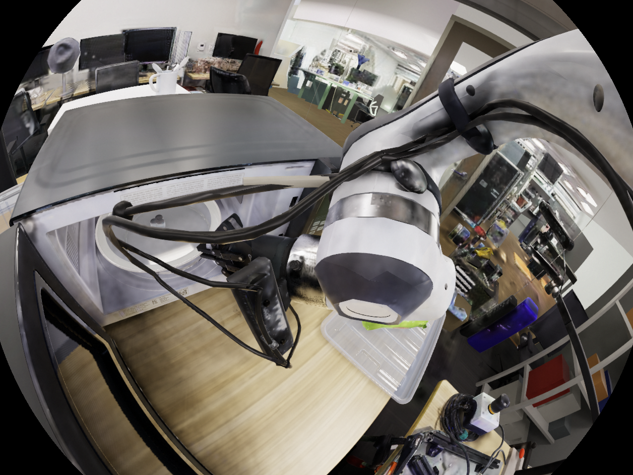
The white mug at pixel <166, 83> lies at a distance from the stop button at pixel <486, 407> of about one hundred twenty-two centimetres.
The direct distance between point <230, 244> and point <155, 229> works out to twenty-three centimetres.
Point <114, 350> is farther from the camera than point <155, 229> by twelve centimetres.
Measured from the camera, the stop button at pixel <486, 407> is thirty-one centimetres away.
